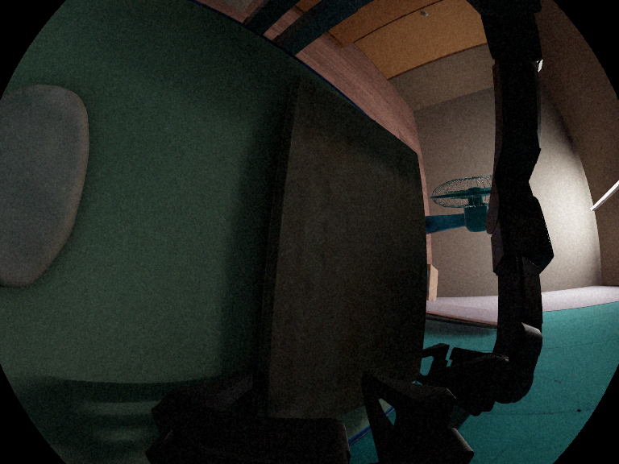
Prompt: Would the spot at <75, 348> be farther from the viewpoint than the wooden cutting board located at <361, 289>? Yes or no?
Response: No.

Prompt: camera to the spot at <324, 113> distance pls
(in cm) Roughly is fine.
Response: 19 cm.

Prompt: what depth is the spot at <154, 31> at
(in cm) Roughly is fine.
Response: 10 cm.

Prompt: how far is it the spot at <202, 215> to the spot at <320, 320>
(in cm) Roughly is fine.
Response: 11 cm.

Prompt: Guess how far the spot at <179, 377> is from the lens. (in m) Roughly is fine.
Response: 0.10 m.

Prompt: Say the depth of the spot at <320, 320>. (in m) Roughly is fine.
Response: 0.15 m.

